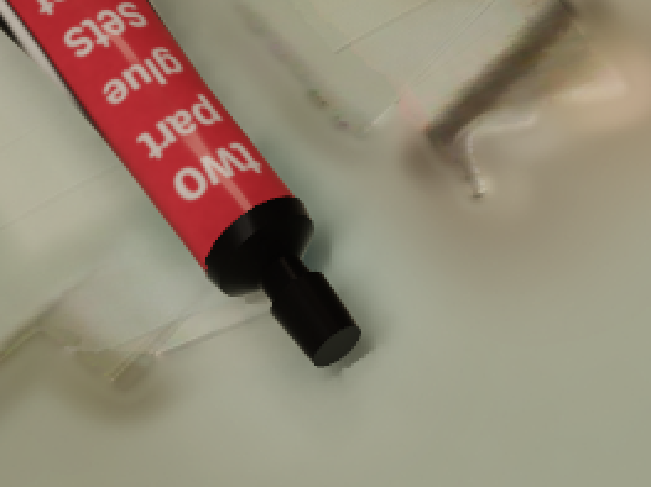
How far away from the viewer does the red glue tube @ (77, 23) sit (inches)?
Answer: 22.8
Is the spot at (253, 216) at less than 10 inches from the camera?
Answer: No
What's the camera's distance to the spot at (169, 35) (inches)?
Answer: 22.9
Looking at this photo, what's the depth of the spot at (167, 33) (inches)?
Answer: 22.9
